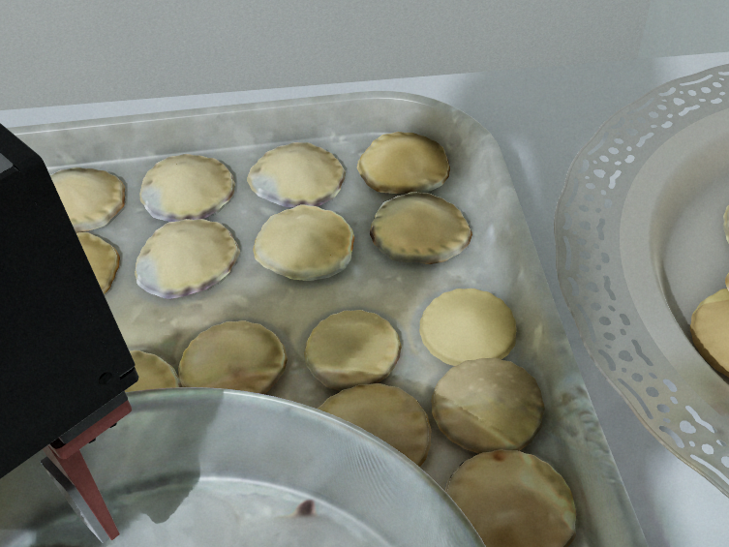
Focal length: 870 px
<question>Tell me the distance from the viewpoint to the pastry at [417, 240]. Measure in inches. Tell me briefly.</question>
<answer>18.8 in, roughly.</answer>
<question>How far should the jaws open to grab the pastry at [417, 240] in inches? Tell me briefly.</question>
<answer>The pastry at [417, 240]: about 2.2 in.</answer>
